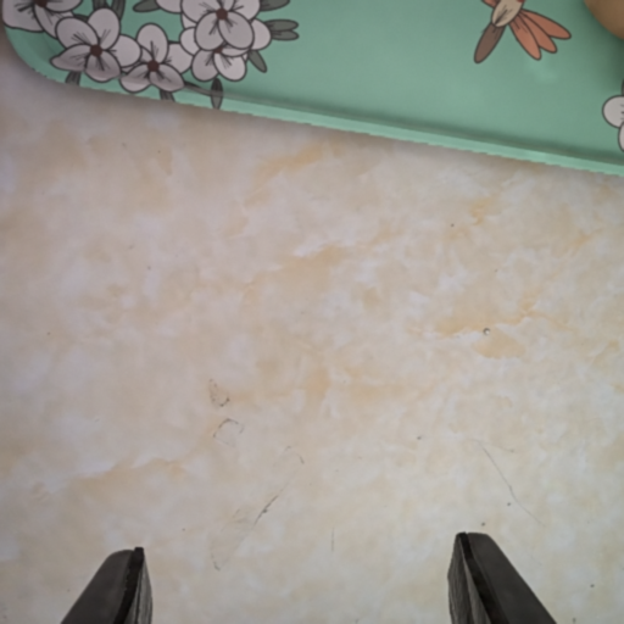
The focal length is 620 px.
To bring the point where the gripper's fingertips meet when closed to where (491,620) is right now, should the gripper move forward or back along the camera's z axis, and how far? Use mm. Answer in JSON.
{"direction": "back", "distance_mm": 21}

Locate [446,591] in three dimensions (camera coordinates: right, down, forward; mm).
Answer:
(71, 148, 331)

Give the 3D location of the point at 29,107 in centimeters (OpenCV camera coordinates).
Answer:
(-13.2, -9.5, 29.1)

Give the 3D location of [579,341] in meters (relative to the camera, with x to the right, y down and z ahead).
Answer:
(0.145, 0.016, 0.338)

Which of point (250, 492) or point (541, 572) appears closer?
point (250, 492)

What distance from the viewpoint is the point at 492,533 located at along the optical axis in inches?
13.13

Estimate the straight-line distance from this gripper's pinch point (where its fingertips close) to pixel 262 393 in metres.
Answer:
0.213

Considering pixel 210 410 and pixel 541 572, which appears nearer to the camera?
pixel 210 410

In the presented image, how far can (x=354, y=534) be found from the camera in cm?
32.2

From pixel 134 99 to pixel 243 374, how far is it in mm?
143

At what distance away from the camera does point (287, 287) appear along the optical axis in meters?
0.312

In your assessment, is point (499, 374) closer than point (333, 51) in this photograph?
No

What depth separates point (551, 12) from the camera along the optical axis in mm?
326

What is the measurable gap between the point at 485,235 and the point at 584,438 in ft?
0.406

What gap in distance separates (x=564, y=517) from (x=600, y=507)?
2.1cm

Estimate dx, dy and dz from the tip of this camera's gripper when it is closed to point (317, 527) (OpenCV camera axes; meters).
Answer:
(0.004, 0.066, 0.219)

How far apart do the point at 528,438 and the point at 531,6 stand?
227mm

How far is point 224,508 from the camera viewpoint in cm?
31.1

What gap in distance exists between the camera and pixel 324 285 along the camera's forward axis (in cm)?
31.5

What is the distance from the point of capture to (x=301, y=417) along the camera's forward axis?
1.035ft

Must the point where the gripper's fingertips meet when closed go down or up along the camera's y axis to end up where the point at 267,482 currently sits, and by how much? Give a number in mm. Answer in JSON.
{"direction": "down", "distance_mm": 42}

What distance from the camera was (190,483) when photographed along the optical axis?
30.8 centimetres

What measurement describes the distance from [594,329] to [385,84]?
17.2cm

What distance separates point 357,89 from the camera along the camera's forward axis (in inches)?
12.28
